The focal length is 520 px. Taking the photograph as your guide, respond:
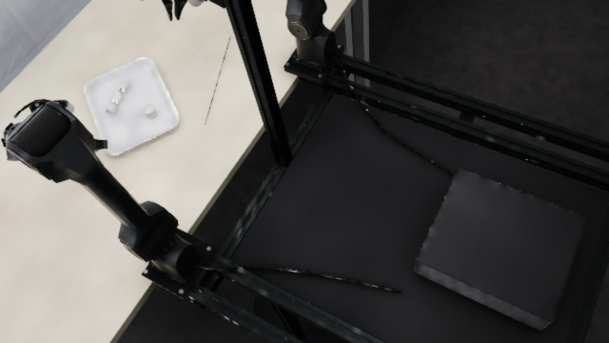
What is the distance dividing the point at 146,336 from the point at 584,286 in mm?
1398

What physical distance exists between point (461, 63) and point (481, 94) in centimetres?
18.2

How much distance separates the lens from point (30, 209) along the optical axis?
125.2cm

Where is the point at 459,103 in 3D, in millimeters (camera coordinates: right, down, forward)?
(366, -161, 1242)

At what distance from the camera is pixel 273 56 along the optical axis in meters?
1.399

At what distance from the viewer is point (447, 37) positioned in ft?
7.614

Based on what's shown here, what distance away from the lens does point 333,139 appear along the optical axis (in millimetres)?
1260

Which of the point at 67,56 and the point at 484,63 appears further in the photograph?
the point at 484,63

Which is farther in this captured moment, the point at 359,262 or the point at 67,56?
the point at 67,56

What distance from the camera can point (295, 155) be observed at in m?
1.251

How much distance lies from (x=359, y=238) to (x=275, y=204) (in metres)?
0.207

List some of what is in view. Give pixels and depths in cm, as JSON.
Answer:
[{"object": "white tray", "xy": [135, 124], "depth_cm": 133.6}, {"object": "rectangular box", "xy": [510, 273], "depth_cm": 98.4}]

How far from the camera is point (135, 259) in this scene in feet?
3.790

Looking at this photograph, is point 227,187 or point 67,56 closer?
point 67,56

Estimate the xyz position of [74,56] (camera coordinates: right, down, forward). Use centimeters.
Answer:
(-65.1, -32.5, 148.7)

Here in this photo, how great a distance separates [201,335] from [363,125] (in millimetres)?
992

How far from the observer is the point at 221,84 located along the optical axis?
1.373 meters

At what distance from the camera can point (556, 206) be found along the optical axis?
1.039 m
